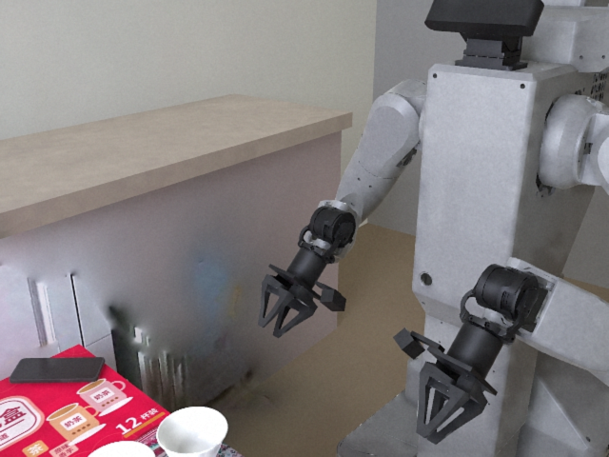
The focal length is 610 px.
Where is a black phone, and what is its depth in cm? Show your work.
Location: (94, 367)
Edges: (13, 370), (101, 369)
Apparent size = √((101 - 13)² + (370 - 369)²) = 88 px
True size ≈ 16.8 cm
Distance = focal length × true size / apparent size = 610 × 16.8 / 88 = 116.5 cm
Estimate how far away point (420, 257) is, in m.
1.119
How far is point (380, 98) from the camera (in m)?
1.182
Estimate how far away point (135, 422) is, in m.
1.064
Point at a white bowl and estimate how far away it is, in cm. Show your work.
Location: (179, 429)
Edges: (157, 431), (227, 431)
Apparent size = 227 - 157 = 70 px
True size ≈ 11.0 cm
Distance = focal length × true size / apparent size = 610 × 11.0 / 70 = 95.9 cm
